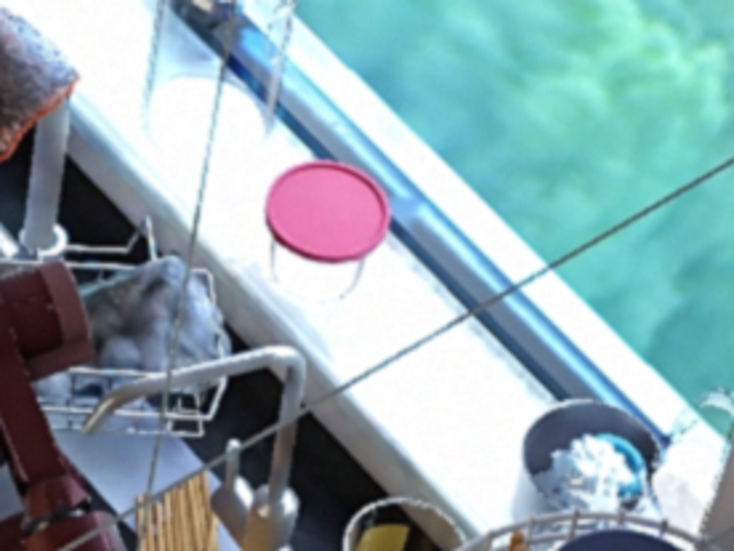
Prompt: Relative to the camera, is the spot at x=30, y=475 farther off than the spot at x=182, y=435?
Response: No

Prompt: Am I right that the spot at x=110, y=504 is closer to the camera than the spot at x=35, y=544, or not?
Response: No

Prompt: How far does the camera sit from the spot at x=575, y=403? No need to be exact.
Response: 9 ft

Prompt: Is the spot at x=267, y=352 less than 5 ft out from the lens?
Response: No

Prompt: What distance separates the spot at x=285, y=358 from the camera? No need to be exact.
Response: 9 ft

Prompt: In the actual world, the spot at x=182, y=435 is how far from the spot at x=267, y=352? No need to be exact.
Response: 1 ft

